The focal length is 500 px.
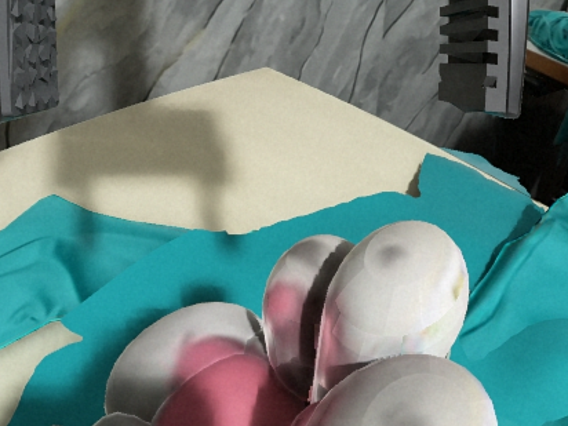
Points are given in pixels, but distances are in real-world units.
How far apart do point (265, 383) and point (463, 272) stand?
0.05 metres

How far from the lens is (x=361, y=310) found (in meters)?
0.08

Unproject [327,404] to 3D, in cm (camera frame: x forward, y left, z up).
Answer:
(6.9, -0.6, -2.7)

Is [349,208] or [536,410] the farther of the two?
[349,208]

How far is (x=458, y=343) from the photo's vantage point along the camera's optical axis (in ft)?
0.92

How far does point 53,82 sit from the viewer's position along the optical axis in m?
0.09

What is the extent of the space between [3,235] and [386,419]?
1.278ft

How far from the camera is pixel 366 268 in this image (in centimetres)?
8.0

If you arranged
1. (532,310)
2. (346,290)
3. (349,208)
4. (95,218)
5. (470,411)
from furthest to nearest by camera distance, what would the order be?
(95,218)
(349,208)
(532,310)
(346,290)
(470,411)

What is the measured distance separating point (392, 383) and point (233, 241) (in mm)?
272

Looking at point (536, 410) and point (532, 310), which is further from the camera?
point (532, 310)

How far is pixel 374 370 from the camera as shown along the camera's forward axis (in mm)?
70

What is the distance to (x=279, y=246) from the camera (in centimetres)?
32.7

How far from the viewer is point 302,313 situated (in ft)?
0.32

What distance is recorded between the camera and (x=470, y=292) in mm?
306

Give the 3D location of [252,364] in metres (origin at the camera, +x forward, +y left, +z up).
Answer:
(0.105, 0.007, -0.033)

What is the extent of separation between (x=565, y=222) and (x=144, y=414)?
0.36 meters

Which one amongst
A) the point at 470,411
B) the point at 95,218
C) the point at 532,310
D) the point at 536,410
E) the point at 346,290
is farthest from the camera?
the point at 95,218

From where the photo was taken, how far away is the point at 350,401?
0.07m

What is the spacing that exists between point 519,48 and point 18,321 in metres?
0.32

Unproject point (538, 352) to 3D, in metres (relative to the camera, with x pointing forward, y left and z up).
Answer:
(0.257, -0.147, -0.079)

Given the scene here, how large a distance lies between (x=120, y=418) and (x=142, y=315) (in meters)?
0.21

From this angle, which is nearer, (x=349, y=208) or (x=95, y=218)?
(x=349, y=208)
